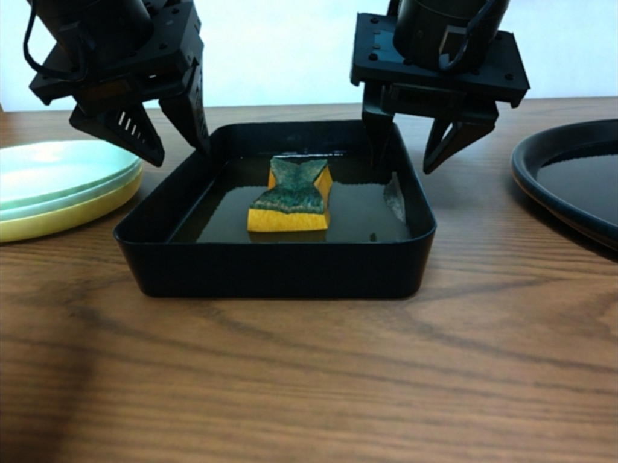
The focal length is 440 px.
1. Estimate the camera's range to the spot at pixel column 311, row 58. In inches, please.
The camera is 29 inches from the spot at pixel column 311, row 58.
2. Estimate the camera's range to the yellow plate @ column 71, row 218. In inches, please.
The camera is 14 inches from the yellow plate @ column 71, row 218.
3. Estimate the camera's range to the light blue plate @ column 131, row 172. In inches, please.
The camera is 15 inches from the light blue plate @ column 131, row 172.
